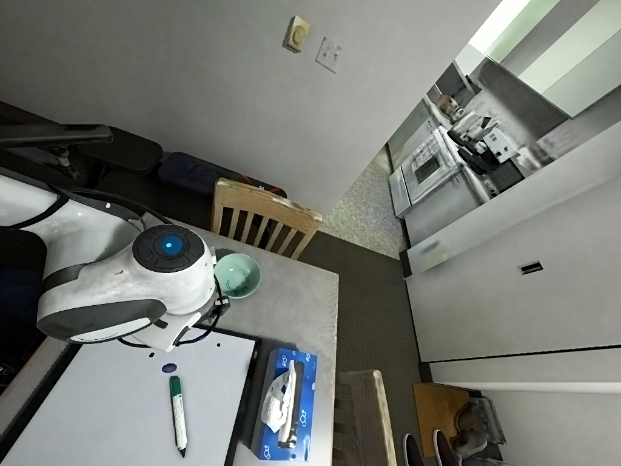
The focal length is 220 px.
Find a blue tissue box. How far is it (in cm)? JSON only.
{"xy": [291, 434], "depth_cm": 51.7}
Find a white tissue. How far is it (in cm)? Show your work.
Position in the image: (272, 406)
Endpoints: (266, 395), (289, 403)
Span in the image = sqrt((289 - 266)^2 + (403 - 395)^2) = 24 px
True span ≈ 6.1 cm
Distance from the camera = focal length * true span / span in the image = 220 * 6.1 / 24 = 55.9 cm
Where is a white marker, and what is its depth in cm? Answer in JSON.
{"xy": [180, 415], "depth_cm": 49.8}
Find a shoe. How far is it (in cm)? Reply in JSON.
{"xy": [440, 440], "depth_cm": 145.6}
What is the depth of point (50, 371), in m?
0.472
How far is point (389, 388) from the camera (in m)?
1.562
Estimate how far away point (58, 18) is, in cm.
100.8
